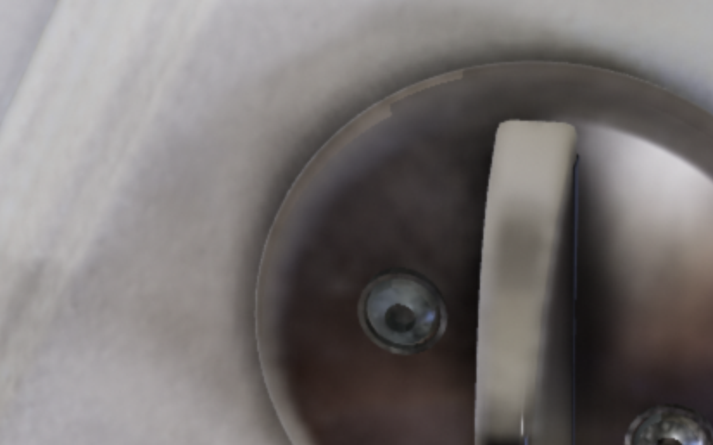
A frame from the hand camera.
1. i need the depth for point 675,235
Roughly 16.4 cm from the viewpoint.
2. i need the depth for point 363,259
Roughly 17.4 cm from the viewpoint.
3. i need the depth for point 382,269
Roughly 17.3 cm from the viewpoint.
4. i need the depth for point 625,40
Roughly 16.9 cm from the viewpoint.
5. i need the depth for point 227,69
Roughly 18.0 cm from the viewpoint.
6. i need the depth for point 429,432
Roughly 17.9 cm from the viewpoint.
